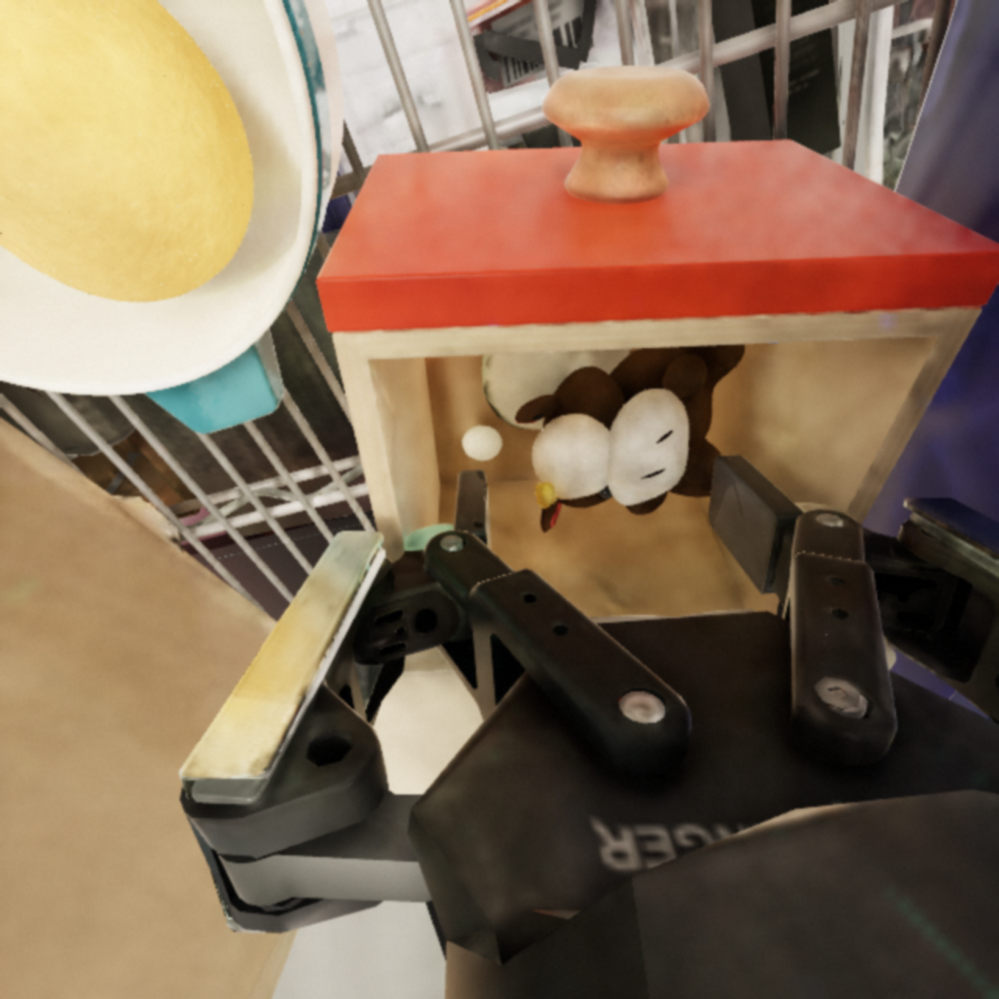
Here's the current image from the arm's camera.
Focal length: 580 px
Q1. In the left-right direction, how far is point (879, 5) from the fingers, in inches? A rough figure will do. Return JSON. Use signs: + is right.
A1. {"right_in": 3}

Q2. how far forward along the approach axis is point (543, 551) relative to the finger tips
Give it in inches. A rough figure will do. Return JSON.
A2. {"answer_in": 1}

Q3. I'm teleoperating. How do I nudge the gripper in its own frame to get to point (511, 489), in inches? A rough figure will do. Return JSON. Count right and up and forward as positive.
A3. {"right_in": -1, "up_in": -1, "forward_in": 2}

